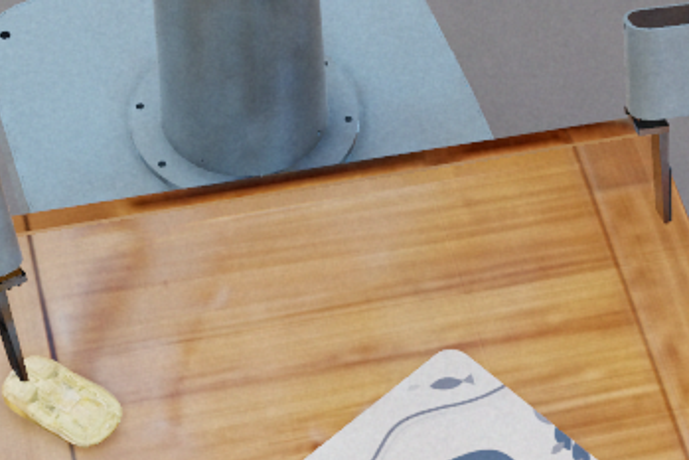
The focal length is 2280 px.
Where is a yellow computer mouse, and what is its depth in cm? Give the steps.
Pixel: (77, 399)
Edges: (46, 430), (76, 374)
Size in pixels = √((76 − 46)² + (430 − 374)²) = 64 px
Physical size ≈ 5.6 cm
Depth = focal length × physical size / size in pixels = 2280 × 5.6 / 64 = 199.5 cm
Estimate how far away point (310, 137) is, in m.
2.45
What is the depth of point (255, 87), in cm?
233.4
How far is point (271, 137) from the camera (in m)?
2.40
